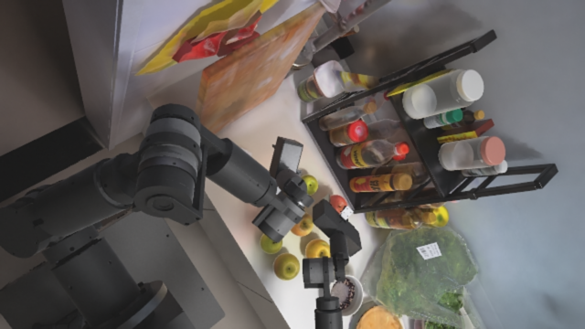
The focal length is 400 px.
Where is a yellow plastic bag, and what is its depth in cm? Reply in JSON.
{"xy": [225, 36], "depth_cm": 75.0}
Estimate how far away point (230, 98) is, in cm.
92.8
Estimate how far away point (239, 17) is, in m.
0.648
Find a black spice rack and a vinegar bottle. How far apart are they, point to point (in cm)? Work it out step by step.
Black spice rack: pixel (430, 150), depth ≈ 103.9 cm
Vinegar bottle: pixel (374, 156), depth ≈ 112.5 cm
Gap in the image plane ≈ 12.8 cm
Depth gap = 112.5 - 103.9 = 8.6 cm
Distance = sqrt(gap in the image plane^2 + depth gap^2) = sqrt(12.8^2 + 8.6^2) = 15.4 cm
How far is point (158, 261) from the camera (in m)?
1.496
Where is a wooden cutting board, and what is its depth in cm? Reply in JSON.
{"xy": [268, 69], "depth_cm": 94.3}
